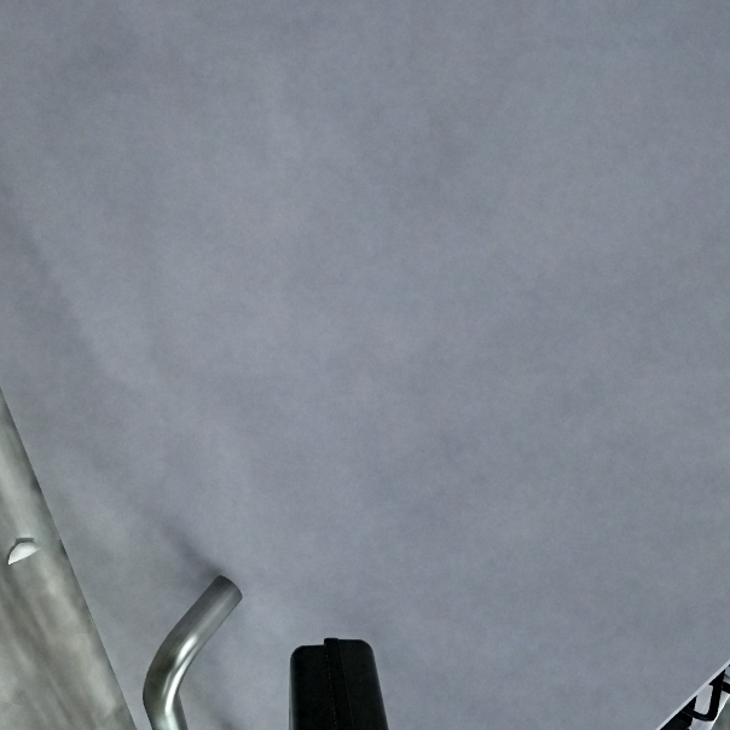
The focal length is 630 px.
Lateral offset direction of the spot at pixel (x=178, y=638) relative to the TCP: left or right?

Left.

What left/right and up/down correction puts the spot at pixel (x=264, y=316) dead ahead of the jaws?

10 mm left; 55 mm up.

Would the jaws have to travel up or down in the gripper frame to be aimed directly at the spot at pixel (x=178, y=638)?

Down.

